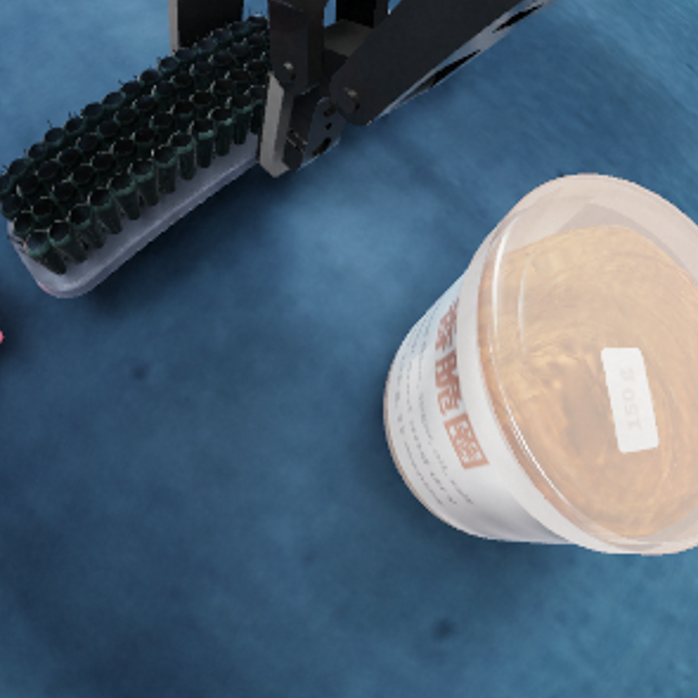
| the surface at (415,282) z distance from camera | 17.0 cm |
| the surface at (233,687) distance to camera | 12.0 cm |
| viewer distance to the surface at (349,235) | 17.0 cm |
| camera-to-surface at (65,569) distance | 12.1 cm |
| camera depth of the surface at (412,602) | 13.8 cm |
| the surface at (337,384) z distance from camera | 15.4 cm |
